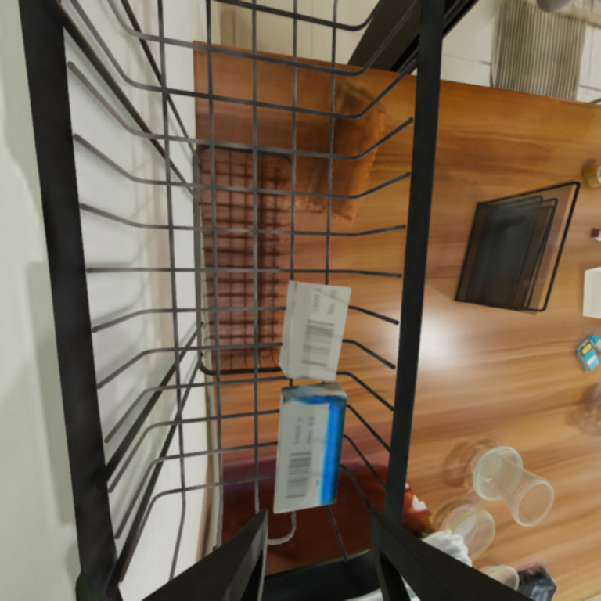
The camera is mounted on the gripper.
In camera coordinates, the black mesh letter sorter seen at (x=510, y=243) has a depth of 15.6 inches.
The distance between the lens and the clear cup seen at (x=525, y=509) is 19.4 inches.
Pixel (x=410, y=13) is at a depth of 4.1 inches.
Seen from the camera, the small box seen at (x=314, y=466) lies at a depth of 6.0 inches.
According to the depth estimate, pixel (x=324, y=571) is 5.1 inches from the camera.
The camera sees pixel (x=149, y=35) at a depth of 4.7 inches.
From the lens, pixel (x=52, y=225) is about 3.0 inches away.
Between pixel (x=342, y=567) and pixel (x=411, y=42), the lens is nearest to pixel (x=342, y=567).
